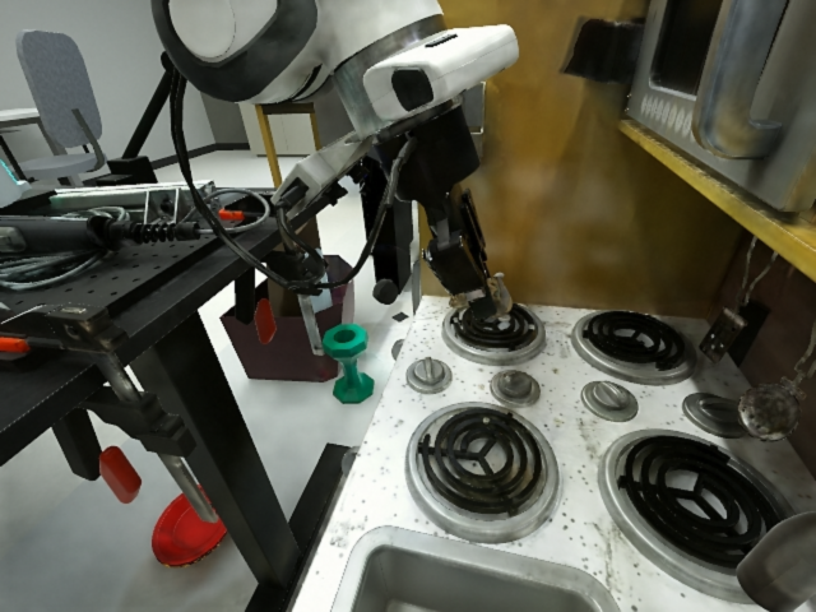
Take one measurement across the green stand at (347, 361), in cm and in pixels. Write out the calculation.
True span ≈ 24.8 cm
Endpoints: (342, 324), (354, 403)
Apparent span = √((354 − 342)² + (403 − 324)²) = 80 px
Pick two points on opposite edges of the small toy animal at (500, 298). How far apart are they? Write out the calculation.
True span ≈ 4.6 cm
Endpoints: (498, 273), (502, 321)
Apparent span = √((502 − 498)² + (321 − 273)²) = 48 px
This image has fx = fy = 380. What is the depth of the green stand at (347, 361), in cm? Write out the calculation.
Depth = focal length × true span ÷ apparent span = 380 × 24.8 ÷ 80 = 117.8 cm
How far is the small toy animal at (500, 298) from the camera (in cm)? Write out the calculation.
Depth = focal length × true span ÷ apparent span = 380 × 4.6 ÷ 48 = 36.4 cm
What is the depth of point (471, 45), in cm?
20.9
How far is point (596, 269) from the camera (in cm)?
50.8
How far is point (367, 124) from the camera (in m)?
0.27
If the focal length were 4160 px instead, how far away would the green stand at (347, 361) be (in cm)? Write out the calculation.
Depth = focal length × true span ÷ apparent span = 4160 × 24.8 ÷ 80 = 1289.6 cm
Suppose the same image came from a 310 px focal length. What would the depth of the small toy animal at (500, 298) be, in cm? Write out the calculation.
Depth = focal length × true span ÷ apparent span = 310 × 4.6 ÷ 48 = 29.7 cm
